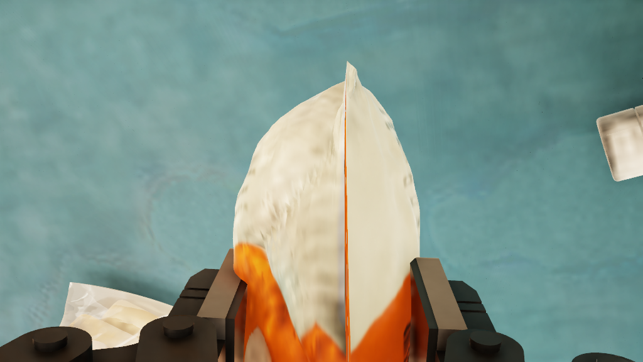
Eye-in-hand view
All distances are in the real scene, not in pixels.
pixel (496, 181) → pixel (294, 78) length: 13 cm
additional distance pixel (76, 56) beyond pixel (524, 115): 6 cm
camera range to pixel (496, 181): 39 cm
